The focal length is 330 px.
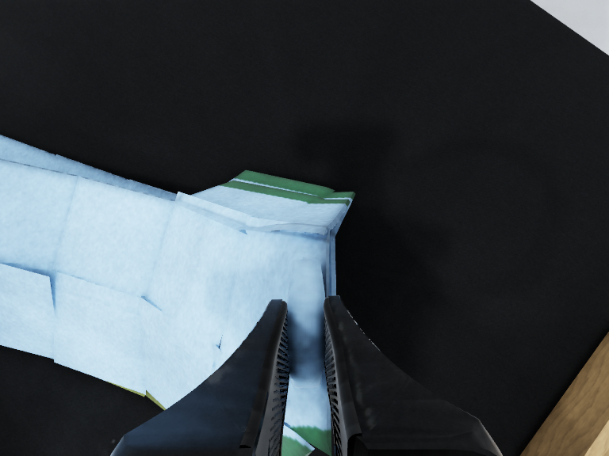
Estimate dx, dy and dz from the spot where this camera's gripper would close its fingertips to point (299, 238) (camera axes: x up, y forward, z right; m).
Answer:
(0.029, 0.018, -0.003)

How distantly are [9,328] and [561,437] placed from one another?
1.279 ft

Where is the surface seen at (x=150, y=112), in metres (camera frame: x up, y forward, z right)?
(0.101, 0.284, -0.134)

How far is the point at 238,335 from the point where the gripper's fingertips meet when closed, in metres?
0.06

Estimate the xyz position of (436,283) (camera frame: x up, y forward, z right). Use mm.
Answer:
(-44, 255, 103)

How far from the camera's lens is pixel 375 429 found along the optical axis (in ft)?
0.16

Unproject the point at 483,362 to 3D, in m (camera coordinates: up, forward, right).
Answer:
(-0.101, 0.244, 0.134)

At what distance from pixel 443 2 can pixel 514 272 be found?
24.5cm

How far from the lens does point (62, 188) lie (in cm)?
22.3

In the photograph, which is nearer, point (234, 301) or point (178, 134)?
point (234, 301)

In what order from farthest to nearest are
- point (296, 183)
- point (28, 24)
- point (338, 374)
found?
point (28, 24) → point (296, 183) → point (338, 374)

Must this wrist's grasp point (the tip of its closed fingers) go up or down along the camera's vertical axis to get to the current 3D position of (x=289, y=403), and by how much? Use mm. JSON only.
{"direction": "down", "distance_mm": 34}

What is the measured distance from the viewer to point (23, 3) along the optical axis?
0.30 metres

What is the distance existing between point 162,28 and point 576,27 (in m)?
0.37

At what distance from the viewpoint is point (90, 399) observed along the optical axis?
0.25 metres

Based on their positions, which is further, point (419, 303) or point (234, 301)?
point (419, 303)

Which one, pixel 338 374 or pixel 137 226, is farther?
pixel 137 226

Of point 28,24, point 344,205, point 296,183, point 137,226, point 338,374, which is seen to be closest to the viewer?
point 338,374

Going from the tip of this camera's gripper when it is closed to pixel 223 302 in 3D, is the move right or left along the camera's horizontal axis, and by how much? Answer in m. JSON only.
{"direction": "left", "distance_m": 0.043}

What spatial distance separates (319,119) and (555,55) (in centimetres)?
21.4

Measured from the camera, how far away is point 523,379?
0.24 meters

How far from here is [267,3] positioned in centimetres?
29.9

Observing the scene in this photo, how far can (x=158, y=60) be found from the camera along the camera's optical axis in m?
0.29

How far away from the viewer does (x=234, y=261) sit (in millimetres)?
172

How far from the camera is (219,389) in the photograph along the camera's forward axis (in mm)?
64

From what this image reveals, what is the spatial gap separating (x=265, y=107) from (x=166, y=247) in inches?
5.85

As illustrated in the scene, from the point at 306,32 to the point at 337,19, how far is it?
3.1cm
